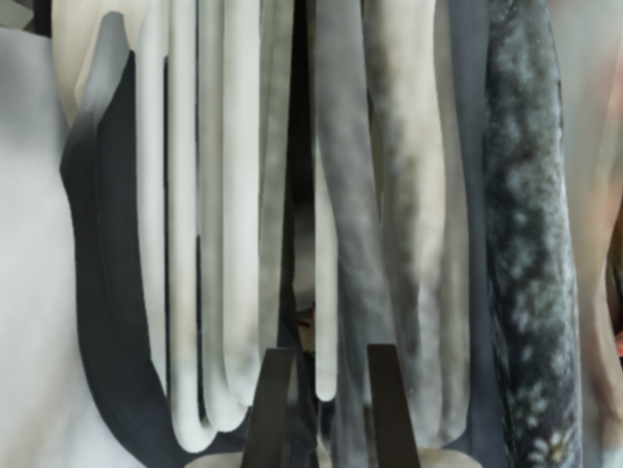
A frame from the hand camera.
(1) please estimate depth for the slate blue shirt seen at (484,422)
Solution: 10.6 cm
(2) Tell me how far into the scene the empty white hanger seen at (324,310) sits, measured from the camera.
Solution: 12.4 cm
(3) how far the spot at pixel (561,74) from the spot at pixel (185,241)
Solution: 15.3 cm
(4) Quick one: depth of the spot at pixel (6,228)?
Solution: 7.9 cm
